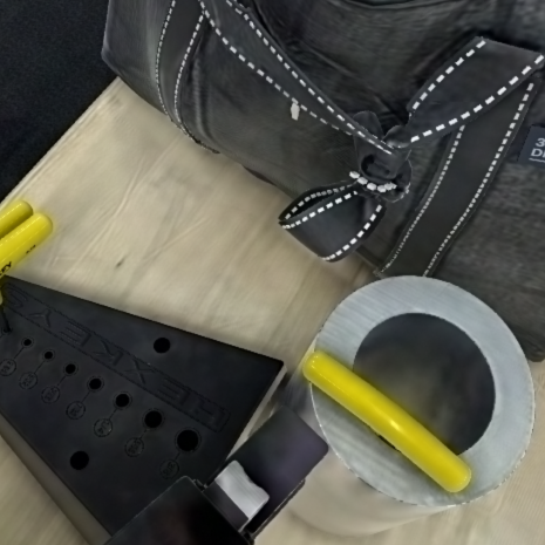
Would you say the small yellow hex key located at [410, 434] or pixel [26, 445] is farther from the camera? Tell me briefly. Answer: Looks like pixel [26, 445].
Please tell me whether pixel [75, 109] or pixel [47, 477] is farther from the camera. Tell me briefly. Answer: Probably pixel [75, 109].
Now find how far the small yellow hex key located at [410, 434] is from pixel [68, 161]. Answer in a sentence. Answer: It's about 0.325m.
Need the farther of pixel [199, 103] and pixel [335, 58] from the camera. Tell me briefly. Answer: Pixel [199, 103], by depth.
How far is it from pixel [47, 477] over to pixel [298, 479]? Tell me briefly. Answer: Around 0.218m, point to point.
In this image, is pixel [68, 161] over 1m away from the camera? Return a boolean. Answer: False
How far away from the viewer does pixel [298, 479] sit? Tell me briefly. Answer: Roughly 0.245m from the viewpoint.
